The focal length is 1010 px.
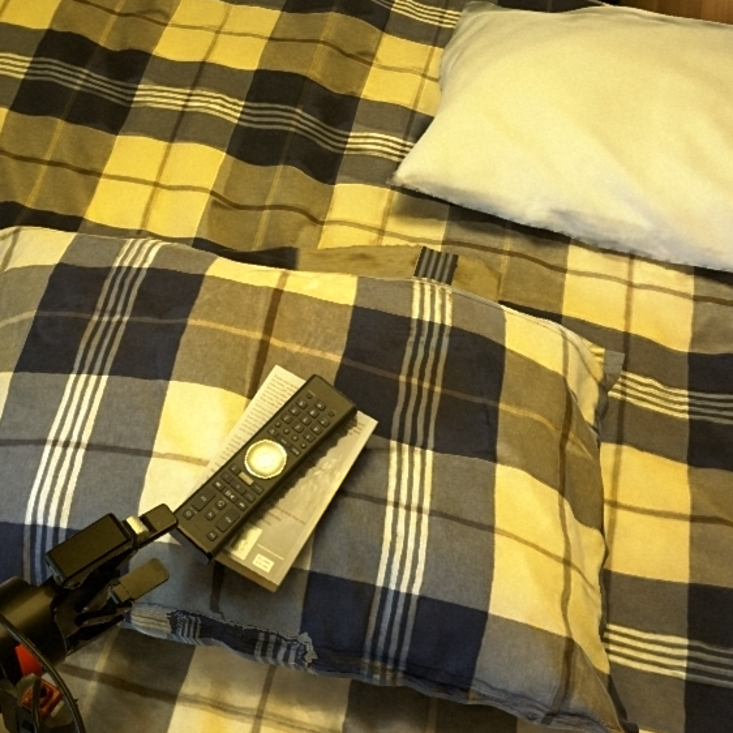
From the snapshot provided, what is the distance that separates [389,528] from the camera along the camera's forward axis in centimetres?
87.5

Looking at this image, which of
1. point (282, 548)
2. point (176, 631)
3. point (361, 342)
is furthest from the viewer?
point (361, 342)

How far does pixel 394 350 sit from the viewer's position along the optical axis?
99.9cm

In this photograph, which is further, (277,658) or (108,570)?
(277,658)

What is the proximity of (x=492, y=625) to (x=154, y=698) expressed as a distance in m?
0.316

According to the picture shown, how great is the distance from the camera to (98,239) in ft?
3.535

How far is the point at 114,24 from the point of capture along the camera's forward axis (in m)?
1.459

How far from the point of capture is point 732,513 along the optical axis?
3.493 feet

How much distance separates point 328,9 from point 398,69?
5.81 inches

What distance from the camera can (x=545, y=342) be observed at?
1.081m

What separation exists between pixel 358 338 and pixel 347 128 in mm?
490

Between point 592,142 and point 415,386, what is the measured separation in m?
0.466

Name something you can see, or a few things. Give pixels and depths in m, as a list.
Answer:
- white pillow [677,149]: 1.269 m
- black remote control [277,441]: 0.846 m

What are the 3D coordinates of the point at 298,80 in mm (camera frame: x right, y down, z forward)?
(-94, -388, 1395)

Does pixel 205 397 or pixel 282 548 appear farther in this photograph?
pixel 205 397

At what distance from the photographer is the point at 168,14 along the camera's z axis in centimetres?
148.9

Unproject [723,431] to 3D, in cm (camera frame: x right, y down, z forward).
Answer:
(39.2, 7.2, 113.1)

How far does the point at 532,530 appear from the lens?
0.909m
